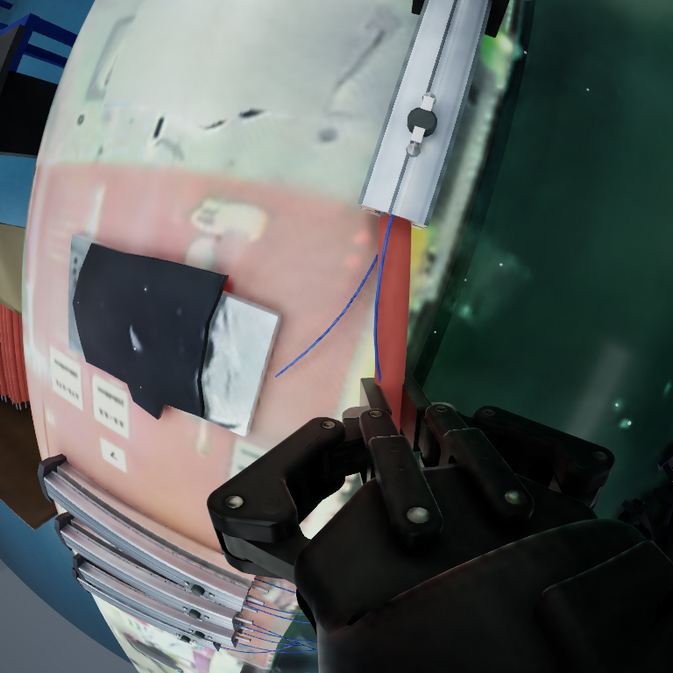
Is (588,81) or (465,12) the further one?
(588,81)

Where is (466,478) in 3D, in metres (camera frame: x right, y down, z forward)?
(0.038, 0.042, 0.090)

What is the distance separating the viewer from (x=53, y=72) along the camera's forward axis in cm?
82.9

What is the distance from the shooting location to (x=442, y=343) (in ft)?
0.588

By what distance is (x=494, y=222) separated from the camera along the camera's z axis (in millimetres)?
158

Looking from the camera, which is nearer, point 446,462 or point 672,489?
point 446,462

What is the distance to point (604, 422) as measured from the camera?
0.568 ft

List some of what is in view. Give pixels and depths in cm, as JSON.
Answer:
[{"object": "red tube", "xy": [20, 377], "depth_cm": 48.0}, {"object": "silver metal bar", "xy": [418, 135], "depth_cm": 10.9}, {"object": "flat rectangular slab", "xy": [225, 374], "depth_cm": 18.9}]

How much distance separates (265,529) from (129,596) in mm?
392

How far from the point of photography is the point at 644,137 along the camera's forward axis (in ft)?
0.403

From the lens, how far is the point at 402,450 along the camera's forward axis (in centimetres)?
9.5

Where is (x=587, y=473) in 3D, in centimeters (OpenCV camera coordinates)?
(7.7, 4.2, 7.9)

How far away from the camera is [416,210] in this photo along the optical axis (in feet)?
0.404

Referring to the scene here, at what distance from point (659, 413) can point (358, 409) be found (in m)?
0.225

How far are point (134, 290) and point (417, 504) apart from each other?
0.626ft

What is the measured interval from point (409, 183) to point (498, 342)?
0.102 m

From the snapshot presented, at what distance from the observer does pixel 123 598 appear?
0.886 feet

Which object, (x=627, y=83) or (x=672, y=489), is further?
(x=672, y=489)
